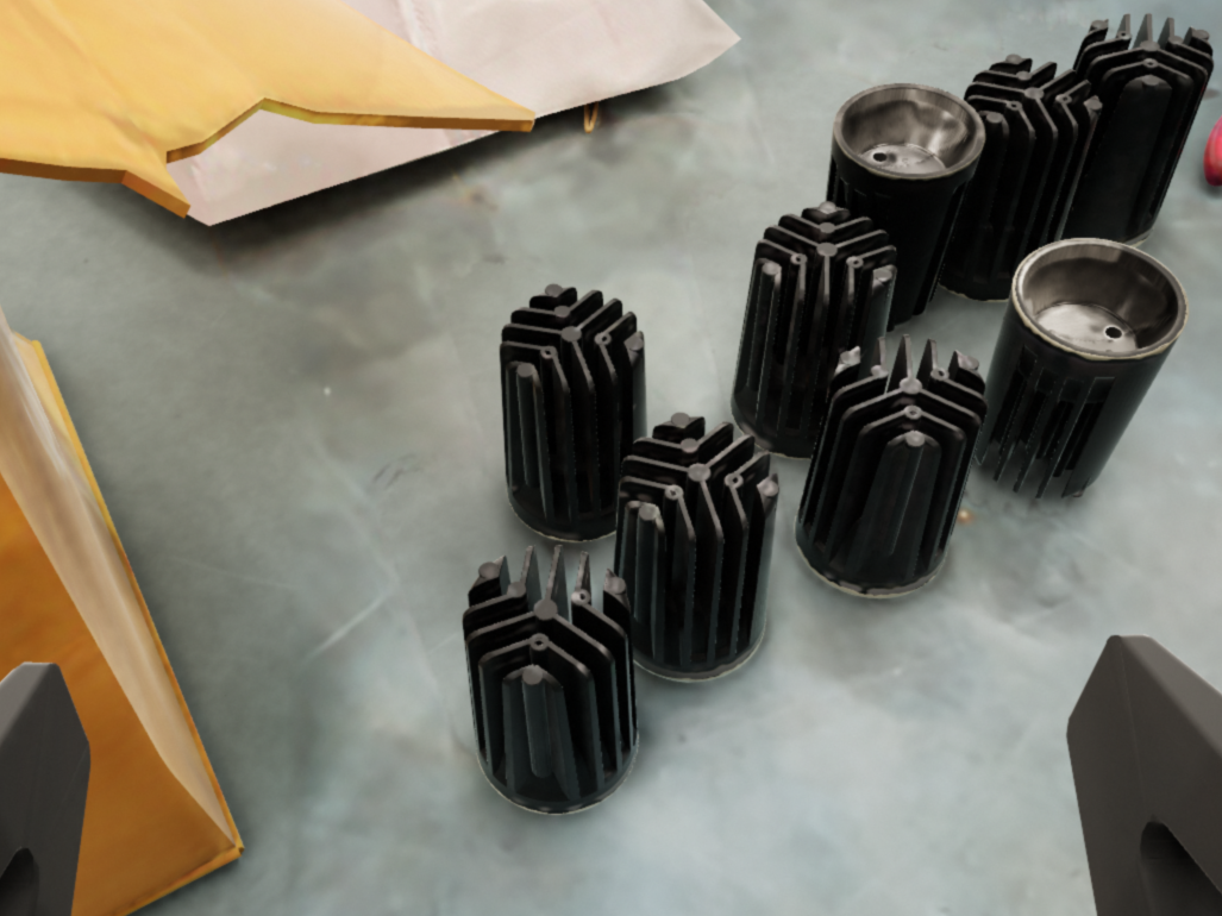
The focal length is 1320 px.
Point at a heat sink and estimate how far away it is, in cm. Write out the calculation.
Position in the image: (691, 590)
Endpoints: (615, 540), (771, 556)
Size in pixels = sqrt((771 - 615)^2 + (556 - 540)^2) = 157 px
True size ≈ 4.5 cm
Distance from the camera = focal length * true size / size in pixels = 1320 * 4.5 / 157 = 37.8 cm
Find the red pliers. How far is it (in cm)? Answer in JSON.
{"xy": [1220, 156], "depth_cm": 51.6}
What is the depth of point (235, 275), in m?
0.529
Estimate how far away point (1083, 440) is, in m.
0.434
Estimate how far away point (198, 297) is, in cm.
52.3
